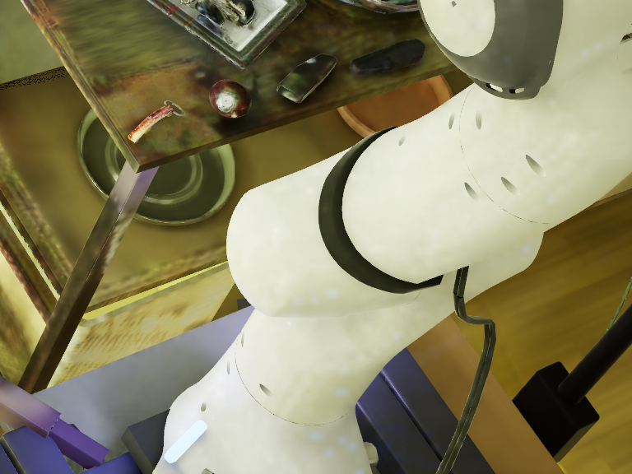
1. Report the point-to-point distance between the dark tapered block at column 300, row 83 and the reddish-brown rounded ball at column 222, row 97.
0.11m
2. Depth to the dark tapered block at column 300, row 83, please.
2.23m
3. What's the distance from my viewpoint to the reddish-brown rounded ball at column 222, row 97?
2.16m
